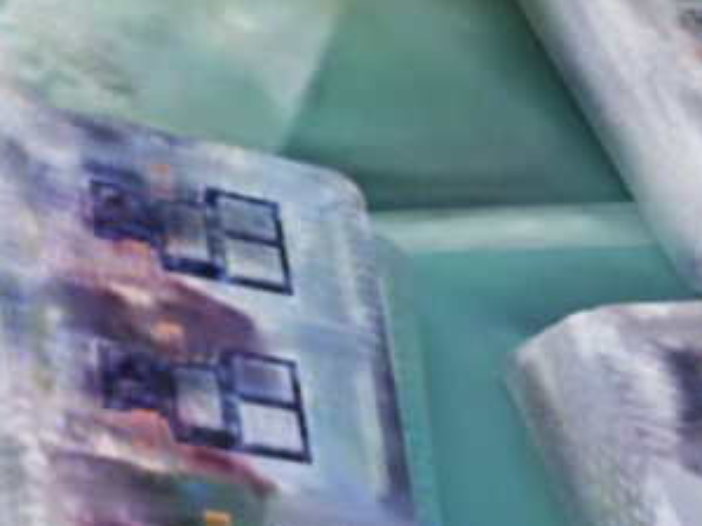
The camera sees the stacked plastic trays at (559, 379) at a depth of 1064 millimetres.
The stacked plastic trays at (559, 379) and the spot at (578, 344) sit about 19 millimetres from each other.
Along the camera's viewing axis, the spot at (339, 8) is 1189 millimetres out.
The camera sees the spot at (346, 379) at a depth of 972 millimetres.
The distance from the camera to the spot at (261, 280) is 977 millimetres.
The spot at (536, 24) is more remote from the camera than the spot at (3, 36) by 216 millimetres.
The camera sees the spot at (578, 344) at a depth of 1059 millimetres.
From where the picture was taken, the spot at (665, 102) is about 1210 millimetres away.
